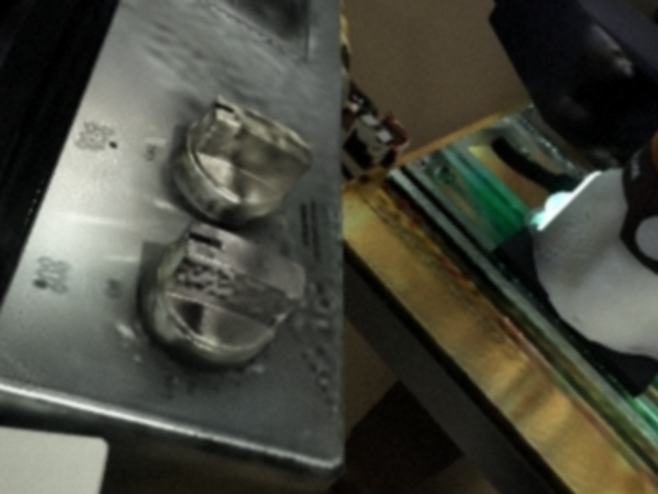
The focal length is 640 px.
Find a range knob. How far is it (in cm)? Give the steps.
Position in the image: (232, 183)
Edge pixels: (186, 131), (286, 197)
Apparent size = sqrt((286 - 186)^2 + (197 - 131)^2) = 120 px
Actual size ≈ 5.0 cm
Distance from the camera = focal length * actual size / apparent size = 640 * 5.0 / 120 = 26.7 cm
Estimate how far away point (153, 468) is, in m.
0.235
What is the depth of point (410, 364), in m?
0.591
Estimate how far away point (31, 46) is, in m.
0.251
